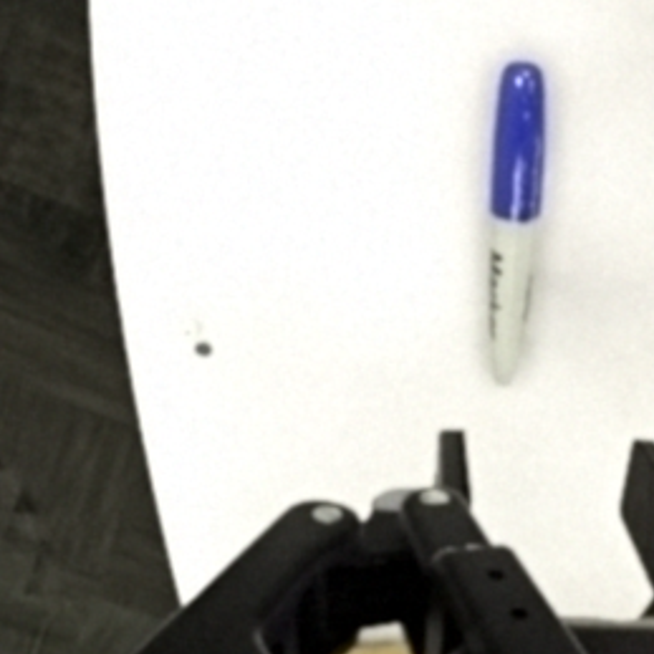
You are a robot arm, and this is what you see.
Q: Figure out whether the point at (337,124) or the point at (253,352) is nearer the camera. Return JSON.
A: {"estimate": "point at (337,124)"}
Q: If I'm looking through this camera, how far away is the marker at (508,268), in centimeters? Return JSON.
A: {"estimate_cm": 24.4}
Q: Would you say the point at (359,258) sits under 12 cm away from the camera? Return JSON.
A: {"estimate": false}
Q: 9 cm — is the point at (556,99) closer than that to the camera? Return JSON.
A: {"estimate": false}
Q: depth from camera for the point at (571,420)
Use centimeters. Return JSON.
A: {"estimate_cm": 30.3}
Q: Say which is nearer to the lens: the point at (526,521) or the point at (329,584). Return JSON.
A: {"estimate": "point at (329,584)"}
